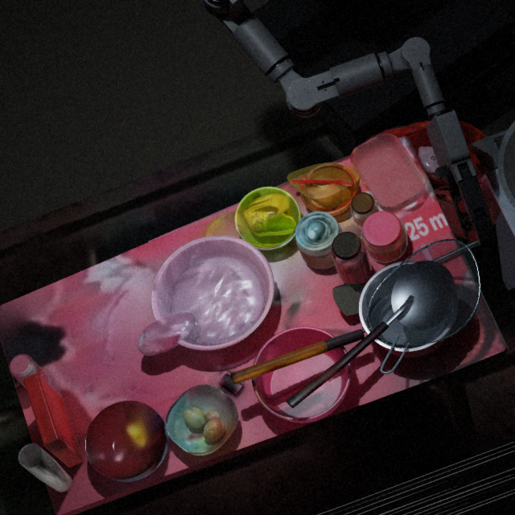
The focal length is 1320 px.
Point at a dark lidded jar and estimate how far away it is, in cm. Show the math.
Position in the image: (360, 273)
Opposite edges: (335, 267), (369, 257)
Size in pixels = √((369 - 335)² + (267 - 257)²) = 35 px
True size ≈ 7.7 cm
Depth = focal length · true size / size in pixels = 1320 · 7.7 / 35 = 290.4 cm
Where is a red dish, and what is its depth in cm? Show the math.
Position in the image: (117, 455)
Opposite edges: (85, 440), (164, 440)
Size in pixels = 164 - 85 = 79 px
True size ≈ 17.9 cm
Depth = focal length · true size / size in pixels = 1320 · 17.9 / 79 = 299.1 cm
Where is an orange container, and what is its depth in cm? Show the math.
Position in the image: (340, 195)
Opposite edges: (301, 192), (359, 175)
Size in pixels = √((359 - 301)² + (192 - 175)²) = 60 px
True size ≈ 14.0 cm
Depth = focal length · true size / size in pixels = 1320 · 14.0 / 60 = 308.0 cm
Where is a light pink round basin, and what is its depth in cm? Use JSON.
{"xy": [169, 274], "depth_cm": 301.9}
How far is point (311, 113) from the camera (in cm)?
306.6
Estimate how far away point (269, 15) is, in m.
3.676
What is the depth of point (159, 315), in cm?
295.7
